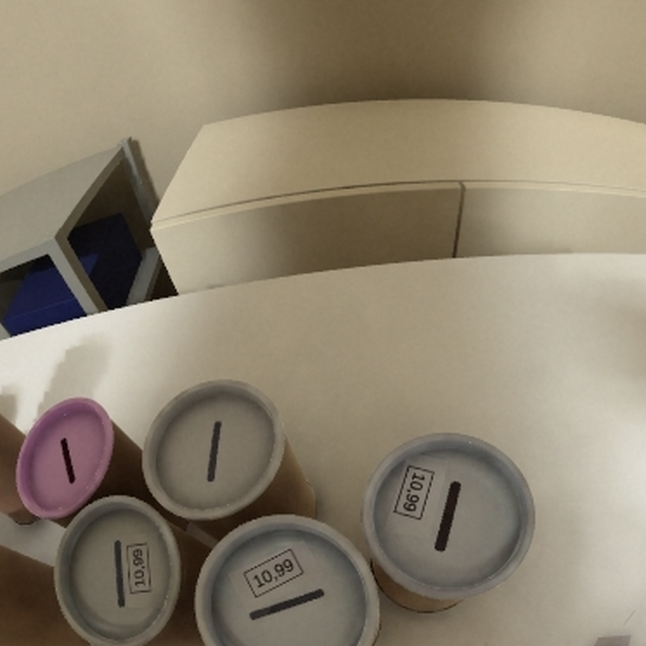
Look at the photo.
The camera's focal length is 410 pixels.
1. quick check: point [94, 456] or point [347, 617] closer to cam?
Point [347, 617]
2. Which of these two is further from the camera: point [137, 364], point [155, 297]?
Point [155, 297]
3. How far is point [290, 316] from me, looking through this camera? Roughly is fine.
38 centimetres
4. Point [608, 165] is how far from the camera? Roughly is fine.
62 centimetres
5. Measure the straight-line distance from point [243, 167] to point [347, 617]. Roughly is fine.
68 centimetres
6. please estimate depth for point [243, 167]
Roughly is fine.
67 centimetres
